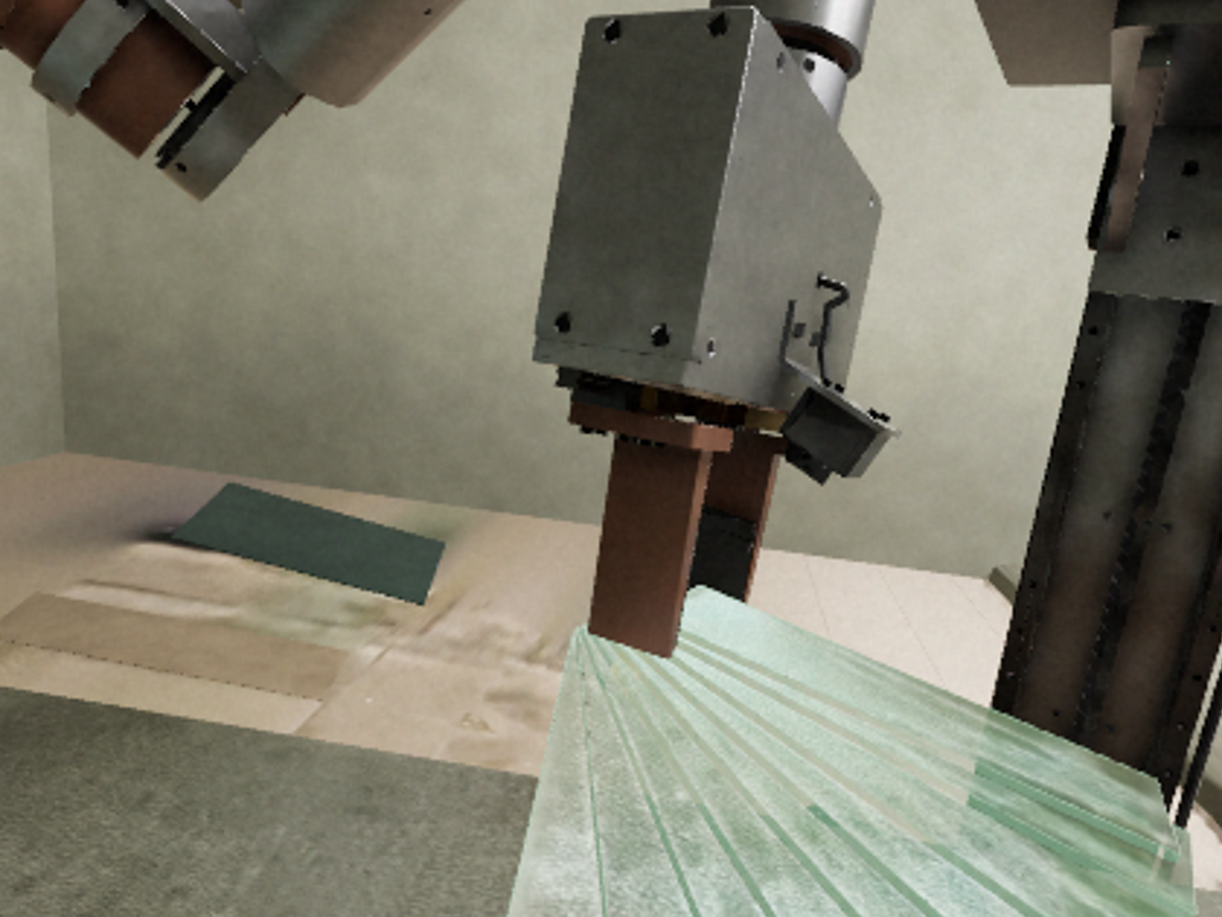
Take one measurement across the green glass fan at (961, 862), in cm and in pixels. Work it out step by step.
True span: about 14.7 cm
Edge pixels: (541, 766), (1195, 916)
Span in pixels = sqrt((1195 - 541)^2 + (916 - 766)^2) = 671 px
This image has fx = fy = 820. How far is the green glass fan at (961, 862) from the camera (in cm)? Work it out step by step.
Depth = focal length * true span / span in pixels = 820 * 14.7 / 671 = 18.0 cm
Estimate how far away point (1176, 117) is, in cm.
52.2
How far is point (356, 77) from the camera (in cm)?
32.8
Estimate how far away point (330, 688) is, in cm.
184.8
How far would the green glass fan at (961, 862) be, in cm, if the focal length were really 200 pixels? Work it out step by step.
Depth = focal length * true span / span in pixels = 200 * 14.7 / 671 = 4.4 cm
